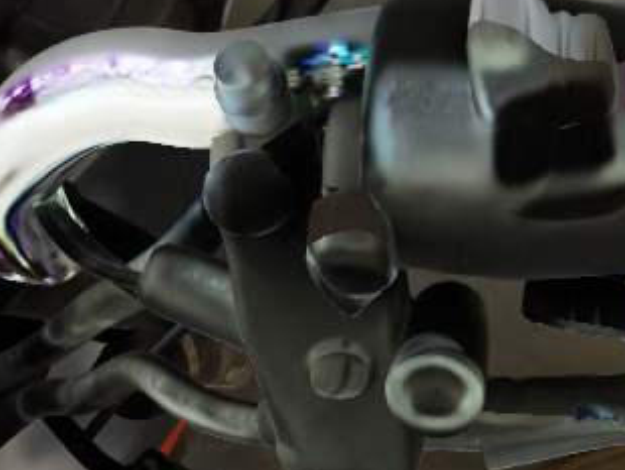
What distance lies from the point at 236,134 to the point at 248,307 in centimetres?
3.7

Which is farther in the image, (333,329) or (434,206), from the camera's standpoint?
(333,329)

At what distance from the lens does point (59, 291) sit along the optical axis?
402 millimetres

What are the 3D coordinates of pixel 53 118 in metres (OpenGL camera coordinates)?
(-0.052, 0.024, -0.204)

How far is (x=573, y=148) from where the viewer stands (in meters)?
0.158

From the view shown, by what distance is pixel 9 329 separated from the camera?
1.592 feet

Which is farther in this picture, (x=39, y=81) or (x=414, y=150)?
(x=39, y=81)

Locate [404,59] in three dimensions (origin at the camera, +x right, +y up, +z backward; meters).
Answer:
(0.015, 0.030, -0.164)

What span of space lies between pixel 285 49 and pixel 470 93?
4.2cm

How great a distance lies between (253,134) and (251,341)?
0.051m

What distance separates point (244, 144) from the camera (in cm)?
19.1

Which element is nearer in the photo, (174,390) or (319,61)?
(319,61)

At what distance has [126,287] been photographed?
0.735 ft

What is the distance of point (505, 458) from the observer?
229 mm

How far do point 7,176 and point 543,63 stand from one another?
12.1cm

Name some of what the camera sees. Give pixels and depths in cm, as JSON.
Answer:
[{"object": "motorcycle component", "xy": [569, 71], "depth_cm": 15.4}]

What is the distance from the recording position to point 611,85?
15.5cm

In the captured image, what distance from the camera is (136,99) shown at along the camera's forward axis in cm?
19.6
